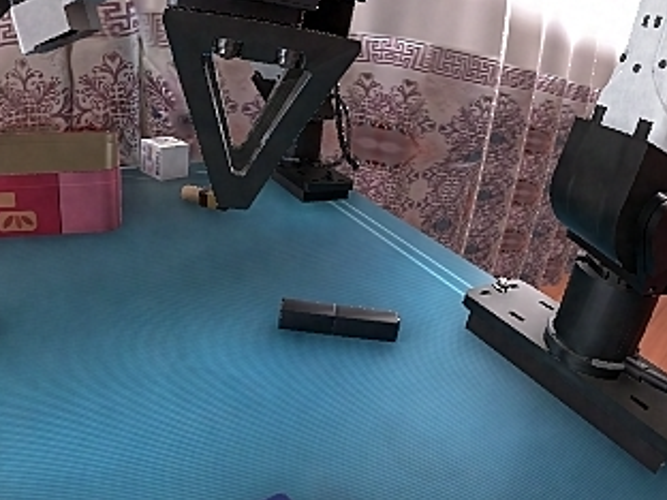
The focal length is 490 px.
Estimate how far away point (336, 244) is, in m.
0.476
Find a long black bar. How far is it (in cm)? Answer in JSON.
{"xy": [381, 323], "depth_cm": 32.1}
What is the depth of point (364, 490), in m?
0.208
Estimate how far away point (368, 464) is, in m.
0.223
